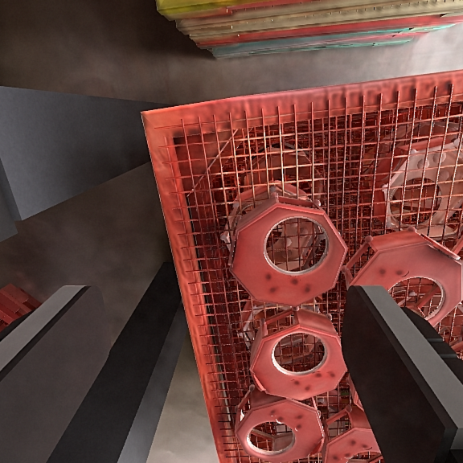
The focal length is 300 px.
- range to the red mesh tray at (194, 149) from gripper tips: 28 centimeters
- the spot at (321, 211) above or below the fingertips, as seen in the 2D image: above
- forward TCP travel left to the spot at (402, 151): 29 centimeters
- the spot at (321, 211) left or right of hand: right
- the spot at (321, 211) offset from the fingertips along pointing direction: 21 centimeters
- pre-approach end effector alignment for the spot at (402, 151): right: 18 centimeters and up: 1 centimeter
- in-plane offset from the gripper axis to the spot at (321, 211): right: 8 centimeters and down: 4 centimeters
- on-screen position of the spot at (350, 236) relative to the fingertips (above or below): above
